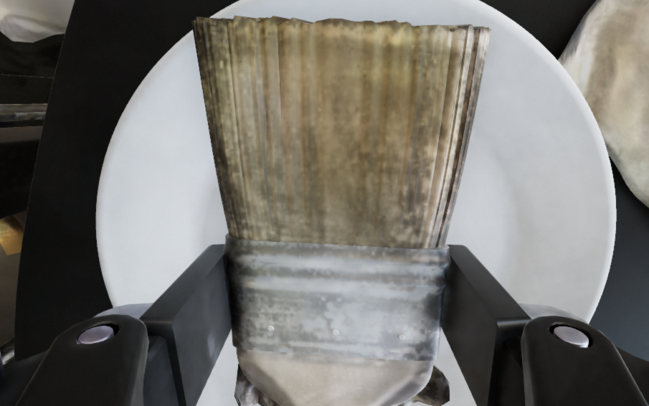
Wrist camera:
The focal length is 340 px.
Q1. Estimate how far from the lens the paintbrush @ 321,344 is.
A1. 0.090 metres

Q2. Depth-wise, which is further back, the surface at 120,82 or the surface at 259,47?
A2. The surface at 120,82

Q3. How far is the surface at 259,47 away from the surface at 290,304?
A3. 0.062 metres

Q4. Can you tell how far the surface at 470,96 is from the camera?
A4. 0.074 metres

